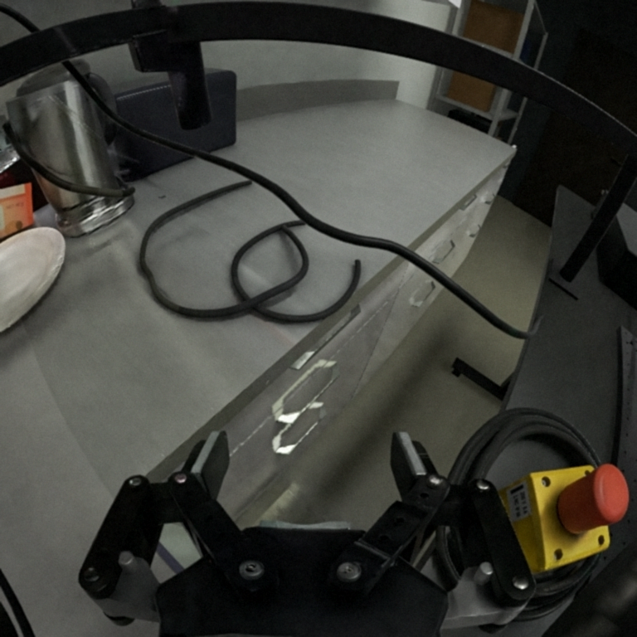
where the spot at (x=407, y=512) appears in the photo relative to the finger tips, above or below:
Below
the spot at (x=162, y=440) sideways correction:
Left: 5.2 inches
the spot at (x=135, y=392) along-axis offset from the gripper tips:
4.1 inches
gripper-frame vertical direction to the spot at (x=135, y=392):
Down
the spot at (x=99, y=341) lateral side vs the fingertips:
Left
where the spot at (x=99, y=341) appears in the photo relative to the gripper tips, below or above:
Above
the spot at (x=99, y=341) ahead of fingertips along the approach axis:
5.7 inches
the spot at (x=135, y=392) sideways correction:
Left: 6.7 inches
